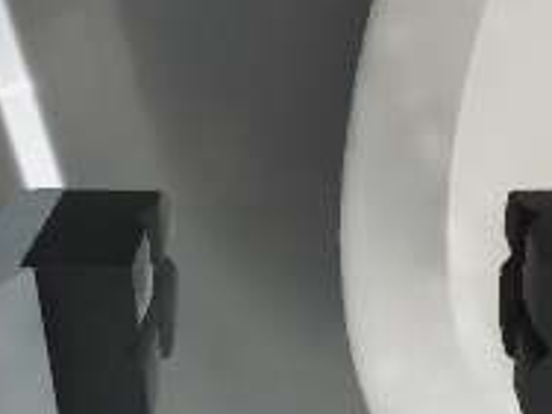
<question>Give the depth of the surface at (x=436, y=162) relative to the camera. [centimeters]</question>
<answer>About 9 cm from the camera.</answer>
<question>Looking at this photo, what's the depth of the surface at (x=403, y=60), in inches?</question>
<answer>Close to 3 in.</answer>
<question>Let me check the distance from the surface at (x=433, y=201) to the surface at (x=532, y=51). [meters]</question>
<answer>roughly 0.07 m</answer>
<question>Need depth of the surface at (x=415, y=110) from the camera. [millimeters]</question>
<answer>It's roughly 89 mm from the lens.</answer>
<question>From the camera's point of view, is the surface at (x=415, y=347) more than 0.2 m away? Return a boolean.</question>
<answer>false</answer>
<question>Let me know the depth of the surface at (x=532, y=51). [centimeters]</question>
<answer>Its depth is about 15 cm.</answer>
